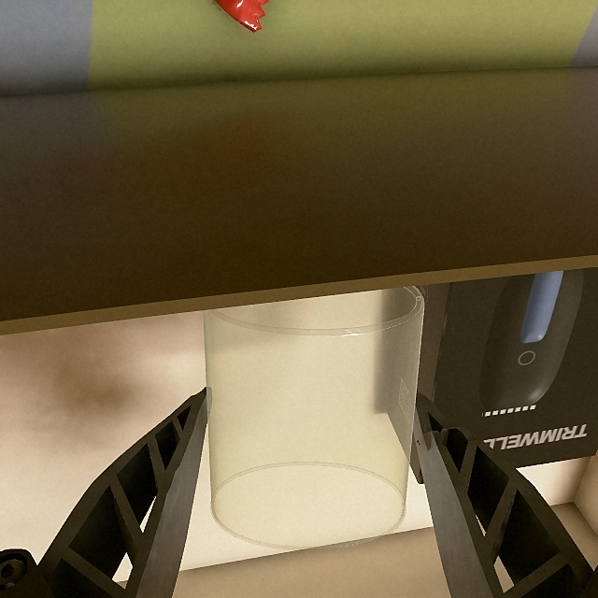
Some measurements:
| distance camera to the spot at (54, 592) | 10.0 cm |
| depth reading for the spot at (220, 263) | 8.3 cm |
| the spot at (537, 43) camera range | 18.7 cm |
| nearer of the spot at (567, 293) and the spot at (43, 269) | the spot at (43, 269) |
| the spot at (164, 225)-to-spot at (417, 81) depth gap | 8.0 cm |
